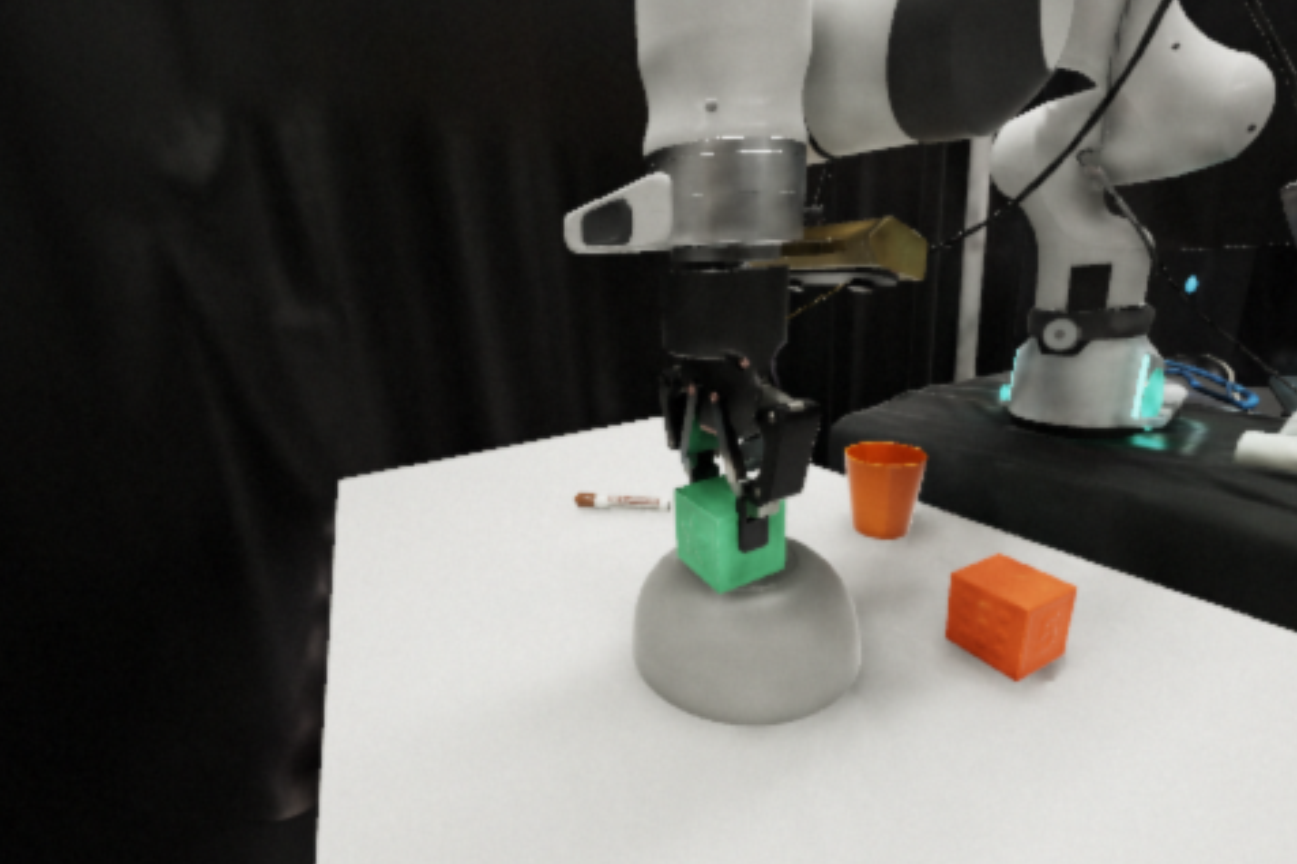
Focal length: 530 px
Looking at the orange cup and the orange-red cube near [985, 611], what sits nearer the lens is the orange-red cube.
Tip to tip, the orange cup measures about 11 cm.
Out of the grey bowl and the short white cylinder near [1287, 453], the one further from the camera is the short white cylinder.
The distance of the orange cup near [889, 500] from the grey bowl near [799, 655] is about 25 cm.
